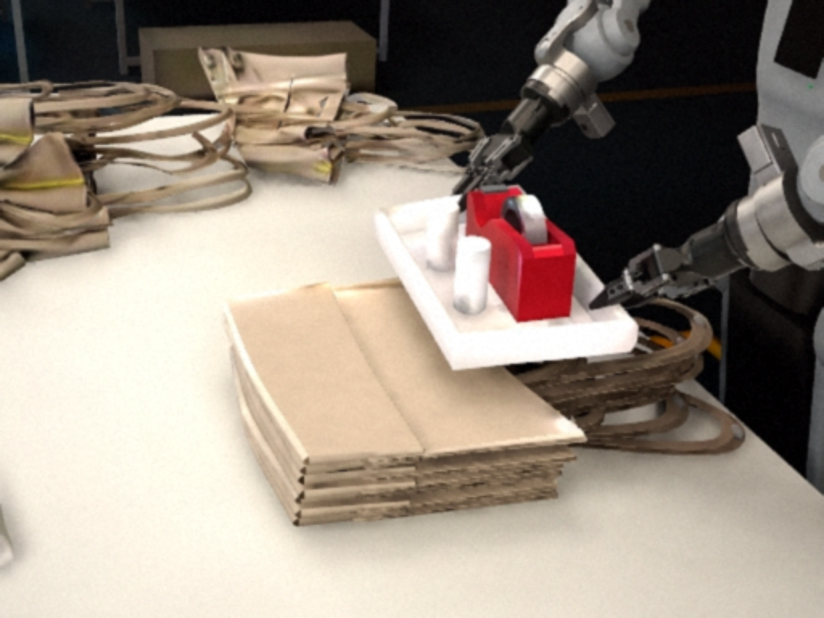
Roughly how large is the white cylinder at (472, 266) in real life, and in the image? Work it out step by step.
Real span ~ 8.4 cm
Edge pixels: (469, 315), (474, 236)
Span in pixels = sqrt((474 - 469)**2 + (315 - 236)**2) = 79 px
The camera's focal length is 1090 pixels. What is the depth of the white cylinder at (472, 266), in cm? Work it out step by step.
Distance = focal length * real span / span in pixels = 1090 * 8.4 / 79 = 115.9 cm
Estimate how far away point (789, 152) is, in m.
1.018
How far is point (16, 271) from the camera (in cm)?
153.8
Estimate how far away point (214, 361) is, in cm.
135.3
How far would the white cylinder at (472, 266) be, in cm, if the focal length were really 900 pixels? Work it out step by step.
Distance = focal length * real span / span in pixels = 900 * 8.4 / 79 = 95.7 cm
